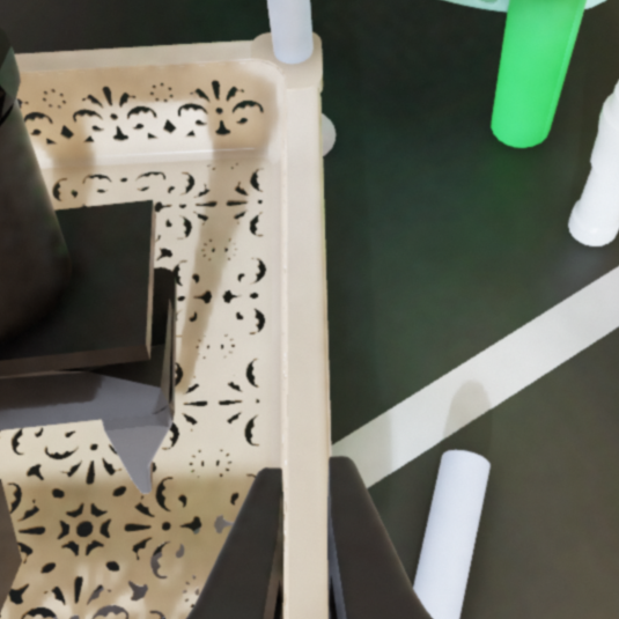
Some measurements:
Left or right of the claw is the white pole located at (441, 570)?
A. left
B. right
B. right
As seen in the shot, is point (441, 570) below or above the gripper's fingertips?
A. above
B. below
B. below
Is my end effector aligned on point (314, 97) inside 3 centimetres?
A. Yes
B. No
B. No
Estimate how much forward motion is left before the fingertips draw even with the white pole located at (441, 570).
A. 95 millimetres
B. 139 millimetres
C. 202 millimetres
A. 95 millimetres
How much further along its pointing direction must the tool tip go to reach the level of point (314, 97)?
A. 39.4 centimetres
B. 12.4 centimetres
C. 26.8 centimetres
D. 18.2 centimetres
C. 26.8 centimetres
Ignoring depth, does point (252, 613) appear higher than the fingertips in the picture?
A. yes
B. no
B. no
